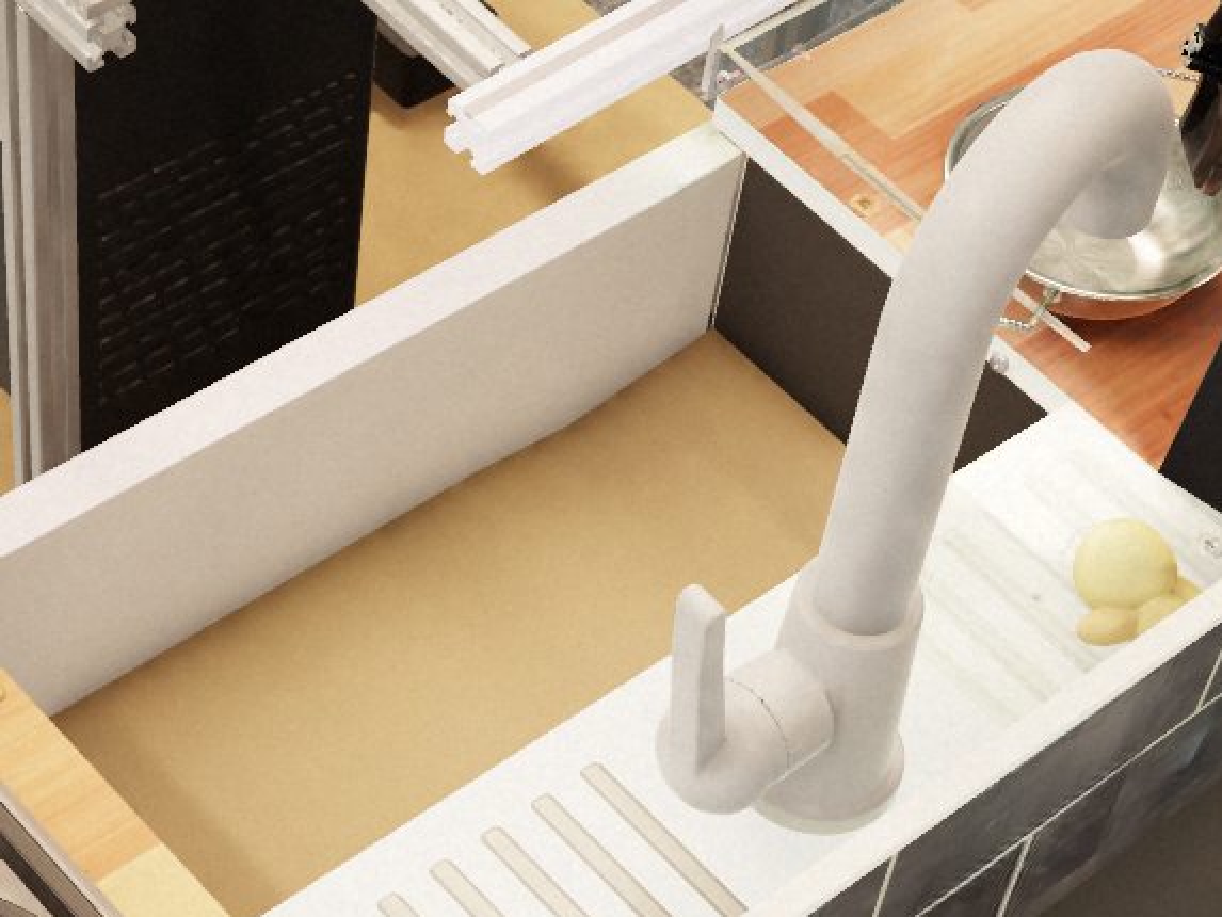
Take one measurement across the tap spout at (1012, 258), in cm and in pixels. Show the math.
Actual span ≈ 15.9 cm
Opposite edges: (810, 587), (1136, 57)
Span in the image = sqrt((1136 - 810)^2 + (587 - 57)^2) = 622 px
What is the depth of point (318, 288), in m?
1.419
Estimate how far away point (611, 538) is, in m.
1.068
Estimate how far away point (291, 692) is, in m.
1.010
